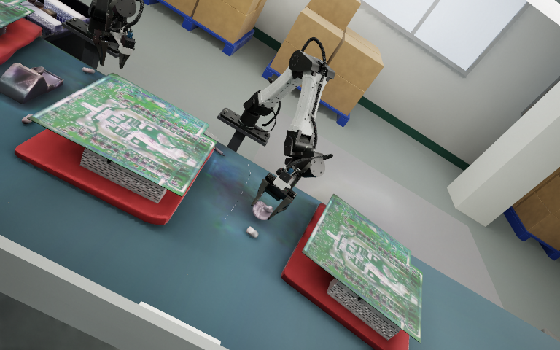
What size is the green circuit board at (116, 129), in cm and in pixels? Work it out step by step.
True size ≈ 35.9 cm
Edges: (61, 99), (196, 173)
Size in pixels = √((196 − 61)² + (173 − 99)²) = 154 px
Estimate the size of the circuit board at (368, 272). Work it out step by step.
True size ≈ 35.8 cm
Edges: (312, 230), (421, 312)
Size in pixels = √((421 − 312)² + (312 − 230)²) = 136 px
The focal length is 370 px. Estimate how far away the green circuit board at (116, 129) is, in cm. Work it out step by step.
Depth = focal length × true size ÷ size in pixels = 370 × 35.9 ÷ 154 = 86.3 cm
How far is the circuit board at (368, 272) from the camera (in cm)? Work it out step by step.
Depth = focal length × true size ÷ size in pixels = 370 × 35.8 ÷ 136 = 97.4 cm
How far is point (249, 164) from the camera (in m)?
1.236
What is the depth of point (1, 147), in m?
0.789
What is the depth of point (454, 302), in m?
1.259
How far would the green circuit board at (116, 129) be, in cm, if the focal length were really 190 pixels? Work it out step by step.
Depth = focal length × true size ÷ size in pixels = 190 × 35.9 ÷ 154 = 44.3 cm
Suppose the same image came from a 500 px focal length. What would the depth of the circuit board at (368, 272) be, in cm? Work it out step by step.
Depth = focal length × true size ÷ size in pixels = 500 × 35.8 ÷ 136 = 131.6 cm
